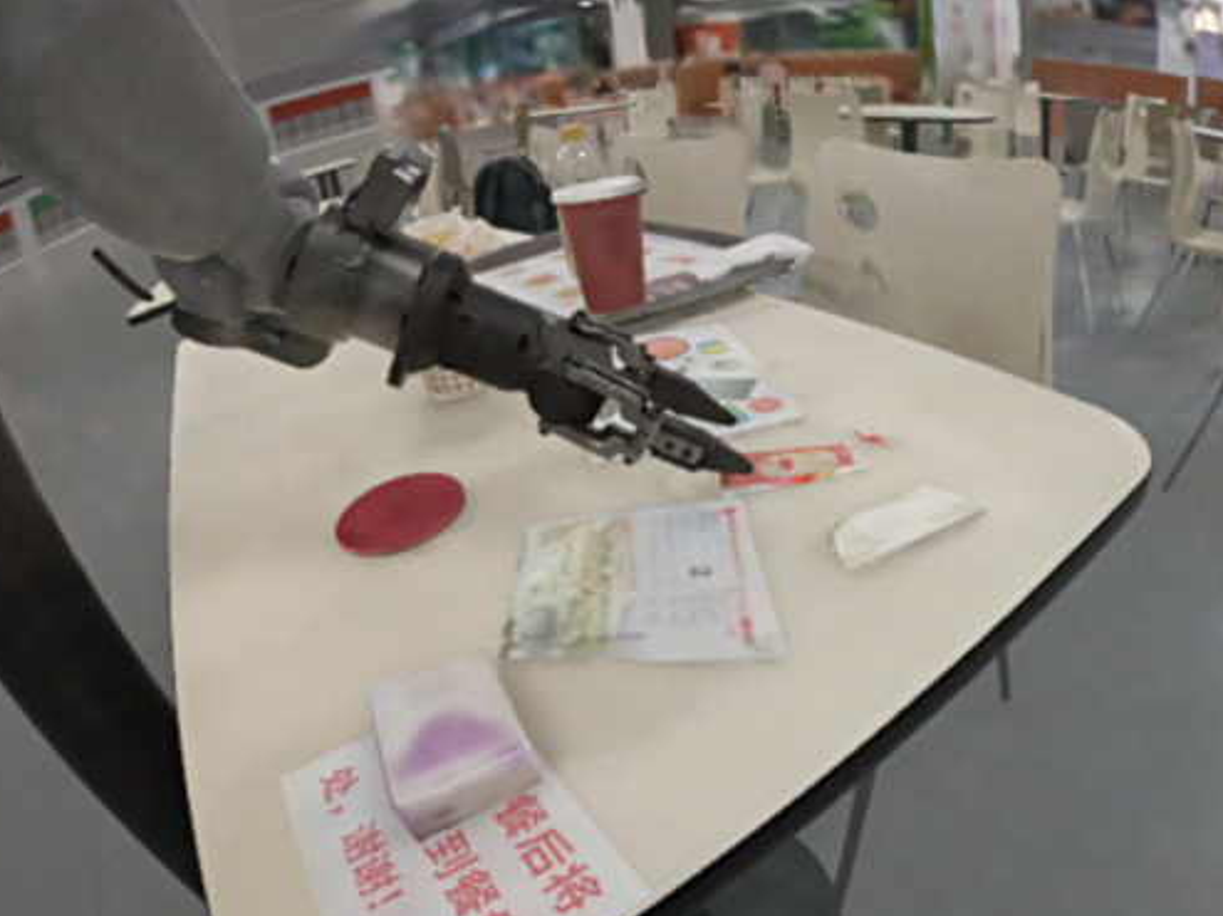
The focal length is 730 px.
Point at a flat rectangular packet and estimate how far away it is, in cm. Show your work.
Position in the image: (635, 597)
Edges: (512, 579), (764, 579)
Apparent size = 764 − 512 = 252 px
Actual size ≈ 12.8 cm
Depth = focal length × actual size ÷ apparent size = 730 × 12.8 ÷ 252 = 37.1 cm
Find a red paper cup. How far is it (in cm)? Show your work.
Position in the image: (587, 226)
Edges: (571, 261), (643, 248)
Apparent size = √((643 − 571)² + (261 − 248)²) = 73 px
Actual size ≈ 7.0 cm
Depth = focal length × actual size ÷ apparent size = 730 × 7.0 ÷ 73 = 70.0 cm
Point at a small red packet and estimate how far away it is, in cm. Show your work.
Position in the image: (803, 461)
Edges: (720, 479), (856, 452)
Apparent size = √((856 − 720)² + (479 − 452)²) = 139 px
Actual size ≈ 8.5 cm
Depth = focal length × actual size ÷ apparent size = 730 × 8.5 ÷ 139 = 44.6 cm
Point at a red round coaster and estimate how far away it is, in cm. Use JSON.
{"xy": [422, 506], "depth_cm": 44.2}
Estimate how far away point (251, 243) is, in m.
0.28
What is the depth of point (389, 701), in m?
0.28
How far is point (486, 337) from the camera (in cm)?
35.1
